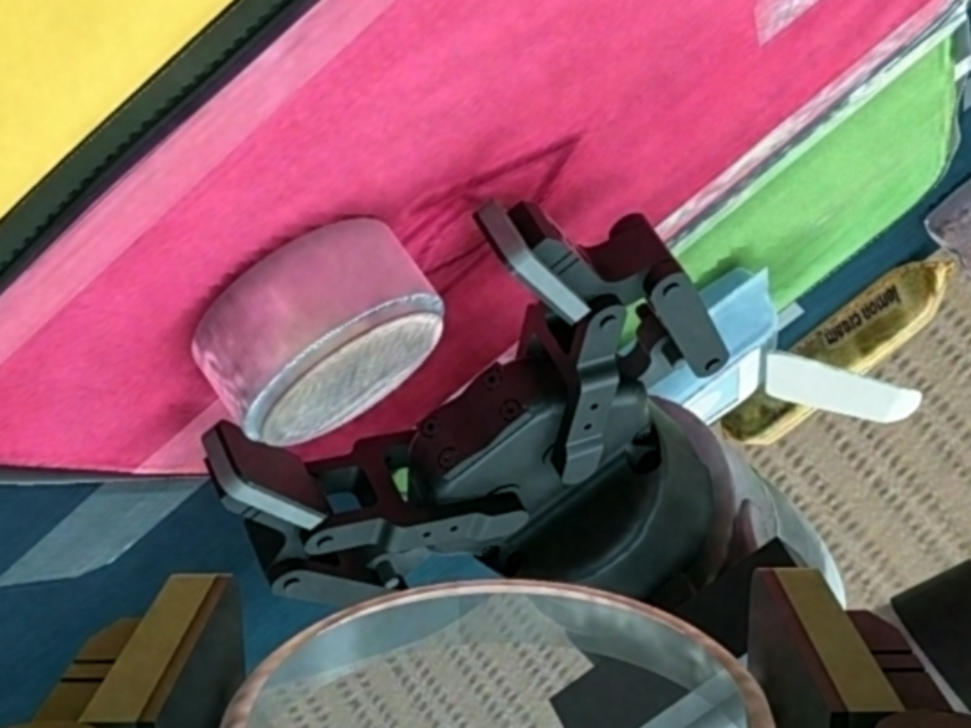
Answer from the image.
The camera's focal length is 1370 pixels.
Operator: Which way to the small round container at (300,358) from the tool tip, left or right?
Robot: Left.
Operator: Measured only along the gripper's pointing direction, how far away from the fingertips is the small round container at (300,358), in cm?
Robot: 16.2cm.
